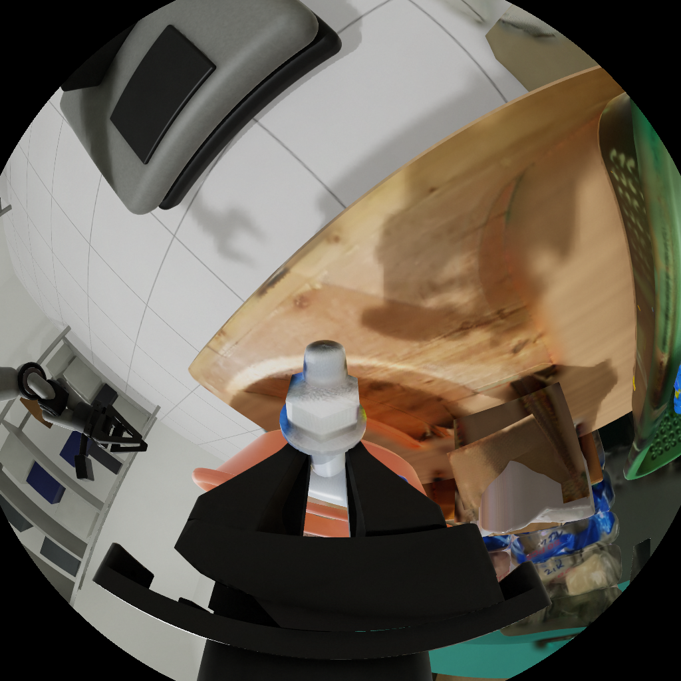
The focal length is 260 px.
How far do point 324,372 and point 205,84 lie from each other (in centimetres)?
40.0

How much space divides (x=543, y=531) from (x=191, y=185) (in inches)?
34.48

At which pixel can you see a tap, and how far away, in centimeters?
(330, 419), 8.5 centimeters

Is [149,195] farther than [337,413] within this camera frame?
Yes

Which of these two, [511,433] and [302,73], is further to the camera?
[302,73]

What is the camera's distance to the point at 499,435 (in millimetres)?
165

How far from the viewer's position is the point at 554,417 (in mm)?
163

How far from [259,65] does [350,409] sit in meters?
0.40

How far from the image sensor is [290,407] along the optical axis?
8.9cm

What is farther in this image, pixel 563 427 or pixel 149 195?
pixel 149 195

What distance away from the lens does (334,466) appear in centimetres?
11.7

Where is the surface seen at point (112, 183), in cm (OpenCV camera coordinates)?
(-43.4, -29.9, 29.5)

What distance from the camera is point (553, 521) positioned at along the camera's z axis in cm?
12.7

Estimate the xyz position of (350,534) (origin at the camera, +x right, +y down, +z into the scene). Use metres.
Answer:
(0.004, 0.079, 0.086)

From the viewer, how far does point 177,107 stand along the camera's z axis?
0.672 ft

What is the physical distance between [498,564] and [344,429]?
0.42 m

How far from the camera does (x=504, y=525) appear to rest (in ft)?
0.41

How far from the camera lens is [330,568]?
38 mm
